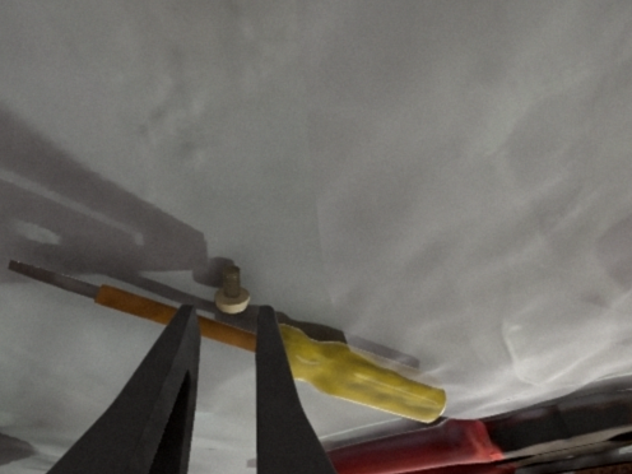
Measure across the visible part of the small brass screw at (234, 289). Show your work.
Real span ≈ 1.2 cm
Edge pixels: (227, 312), (240, 271)
Span in the image = √((240 − 227)² + (312 − 271)²) = 43 px
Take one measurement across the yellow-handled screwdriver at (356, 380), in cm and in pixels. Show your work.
Real span ≈ 1.5 cm
Edge pixels: (350, 401), (364, 358)
Span in the image = √((364 − 350)² + (401 − 358)²) = 45 px
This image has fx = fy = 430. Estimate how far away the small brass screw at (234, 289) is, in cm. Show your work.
Depth = focal length × real span / span in the image = 430 × 1.2 / 43 = 12.0 cm
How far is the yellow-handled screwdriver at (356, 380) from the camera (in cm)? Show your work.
Depth = focal length × real span / span in the image = 430 × 1.5 / 45 = 14.3 cm
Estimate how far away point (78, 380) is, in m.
0.172
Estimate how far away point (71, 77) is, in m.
0.082
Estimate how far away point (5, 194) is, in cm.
10.3
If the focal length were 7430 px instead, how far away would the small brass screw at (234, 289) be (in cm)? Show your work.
Depth = focal length × real span / span in the image = 7430 × 1.2 / 43 = 207.3 cm
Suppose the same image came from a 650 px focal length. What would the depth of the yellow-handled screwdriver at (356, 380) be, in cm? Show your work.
Depth = focal length × real span / span in the image = 650 × 1.5 / 45 = 21.7 cm
